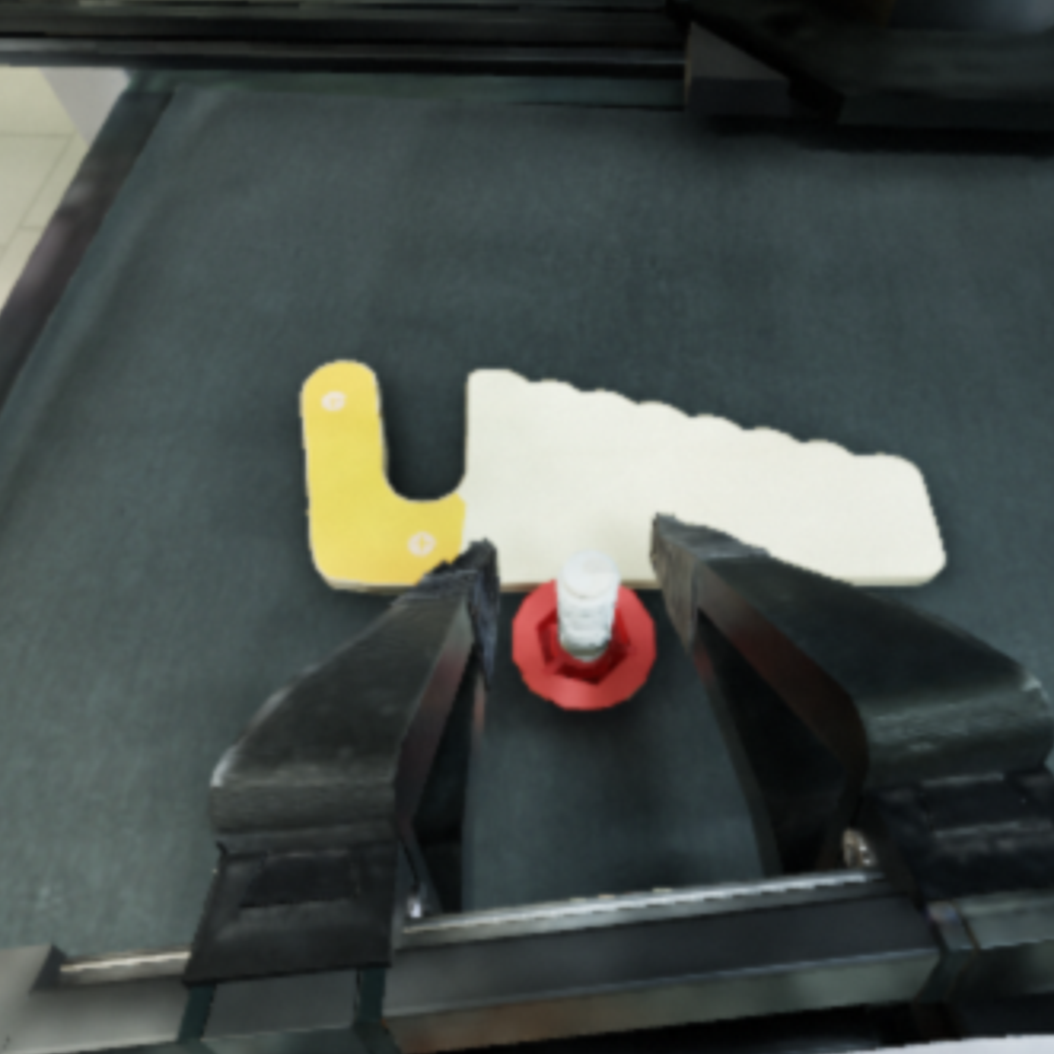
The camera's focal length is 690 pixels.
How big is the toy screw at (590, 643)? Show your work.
Real size ≈ 3.3 cm
Opposite edges: (536, 589), (636, 688)
Size in the image = sqrt((636 - 536)^2 + (688 - 589)^2) = 141 px
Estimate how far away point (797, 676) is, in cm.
8.4
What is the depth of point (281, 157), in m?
0.259
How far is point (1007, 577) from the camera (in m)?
0.179
